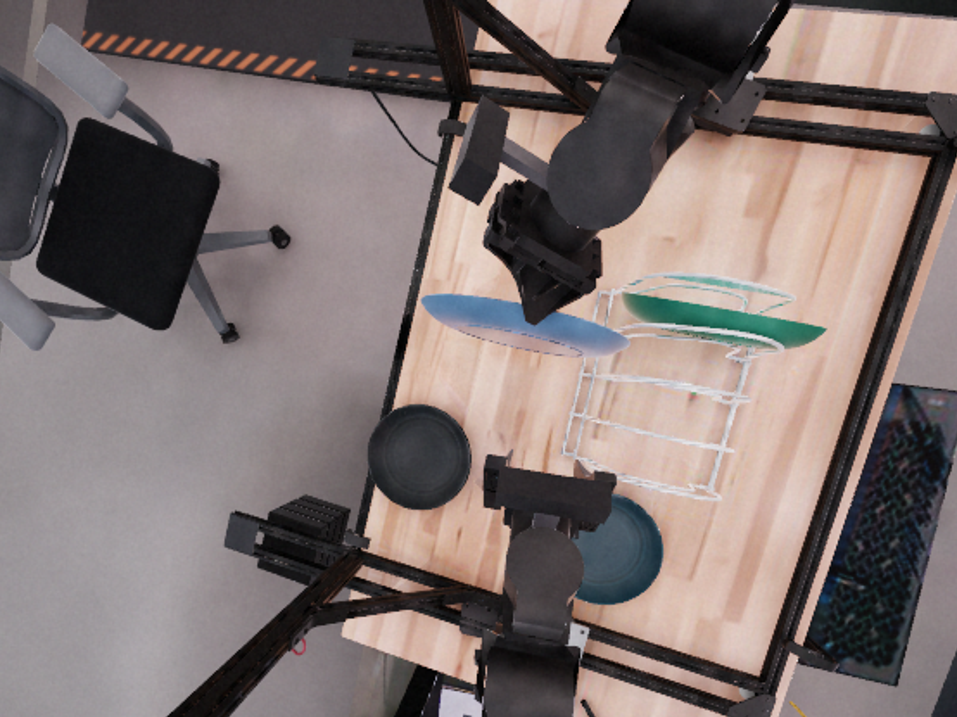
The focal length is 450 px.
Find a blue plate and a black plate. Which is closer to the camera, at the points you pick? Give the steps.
Blue plate: at (500, 320), depth ≈ 47.4 cm
Black plate: at (425, 460), depth ≈ 84.1 cm
Depths: 47.4 < 84.1
Closer: blue plate
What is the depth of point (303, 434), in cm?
176.0
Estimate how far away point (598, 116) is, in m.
0.231
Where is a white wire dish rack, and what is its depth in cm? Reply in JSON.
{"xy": [743, 374], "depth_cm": 70.1}
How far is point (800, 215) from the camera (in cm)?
70.1
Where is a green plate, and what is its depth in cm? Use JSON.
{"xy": [643, 313], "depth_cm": 60.0}
